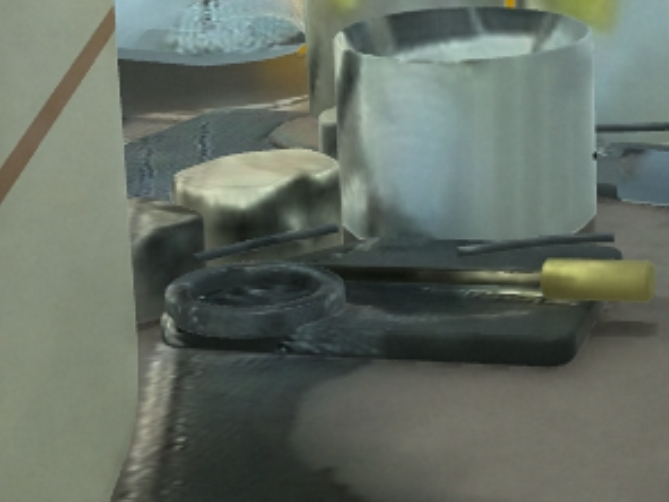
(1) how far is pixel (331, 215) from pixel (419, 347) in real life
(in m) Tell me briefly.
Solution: Roughly 0.104 metres in a straight line.
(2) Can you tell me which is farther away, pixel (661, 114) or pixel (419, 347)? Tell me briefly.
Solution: The more distant is pixel (661, 114).
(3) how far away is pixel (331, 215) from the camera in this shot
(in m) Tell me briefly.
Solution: 0.852 metres, roughly.
